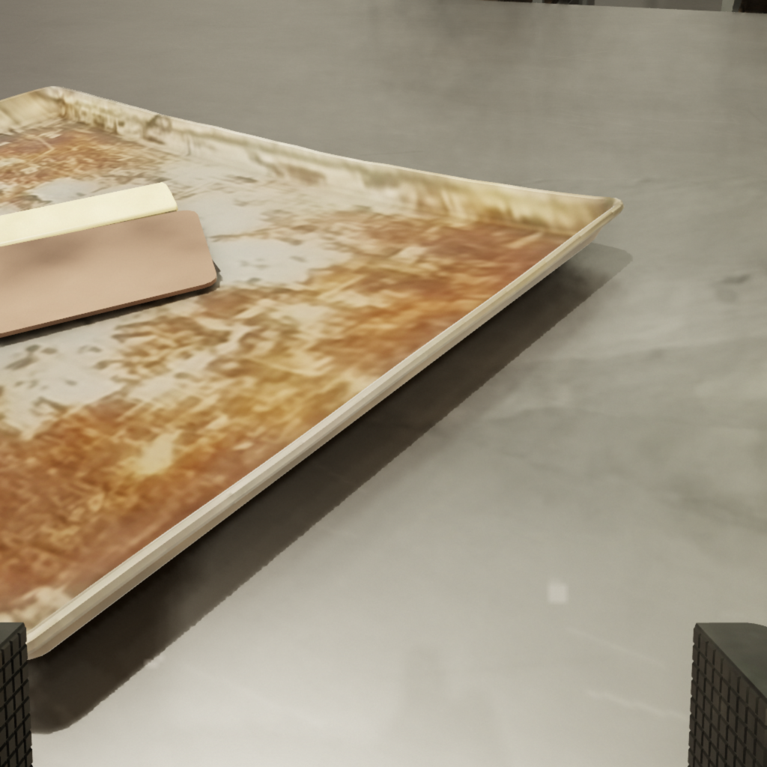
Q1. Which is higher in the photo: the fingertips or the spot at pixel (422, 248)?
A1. In the photo, the spot at pixel (422, 248) appears higher than the fingertips.

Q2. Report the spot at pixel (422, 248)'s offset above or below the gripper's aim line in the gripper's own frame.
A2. The gripper's vertical error to the spot at pixel (422, 248), expressed in its own frame, is 61 mm up.

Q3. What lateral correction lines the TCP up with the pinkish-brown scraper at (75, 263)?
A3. I'd say 145 mm left.

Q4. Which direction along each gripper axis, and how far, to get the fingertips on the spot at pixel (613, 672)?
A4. Using the gripper's own axes, the move from the fingertips to the spot at pixel (613, 672) is 60 mm right, 53 mm down and 121 mm forward.

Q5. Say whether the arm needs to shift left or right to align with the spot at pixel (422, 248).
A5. For the spot at pixel (422, 248), it's right.

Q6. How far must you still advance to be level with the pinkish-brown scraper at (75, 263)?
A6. 330 mm.

